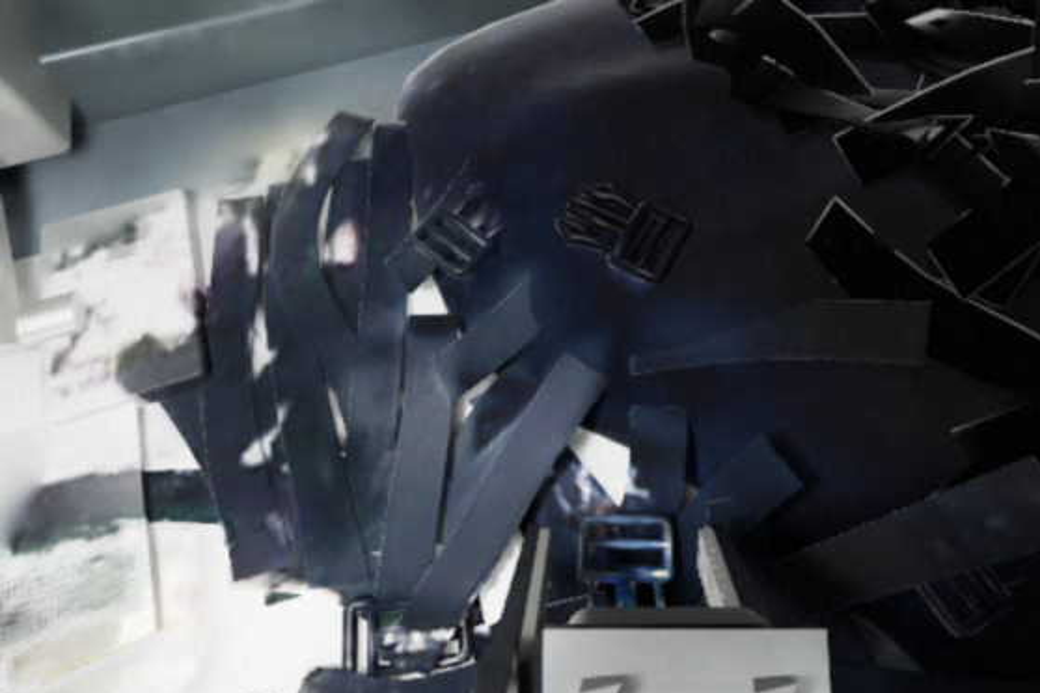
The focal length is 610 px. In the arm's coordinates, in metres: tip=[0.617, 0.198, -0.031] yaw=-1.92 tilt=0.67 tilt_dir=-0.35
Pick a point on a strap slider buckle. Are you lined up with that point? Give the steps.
Strap slider buckle: pixel (384, 639)
Going straight down, the gripper lands at: (621, 559)
Offset right in the picture ≈ -0.078 m
Offset up in the picture ≈ -0.025 m
Picture right, in the arm's axes = (cos(yaw), sin(yaw)) = (cos(-1.92), sin(-1.92)) = (-0.342, -0.940)
Picture up, in the arm's axes = (-sin(yaw), cos(yaw)) = (0.940, -0.342)
Move = offset right × picture right + offset up × picture up = -0.078 × (-0.342, -0.940) + (-0.025) × (0.940, -0.342) = (0.003, 0.082) m
Goal = tip + move = (0.617, 0.198) + (0.003, 0.082) = (0.620, 0.280) m
Distance to move = √(0.003² + 0.082²) = 0.082 m
Lined up (within 0.02 m)? 0.082 ≥ 0.02, so no
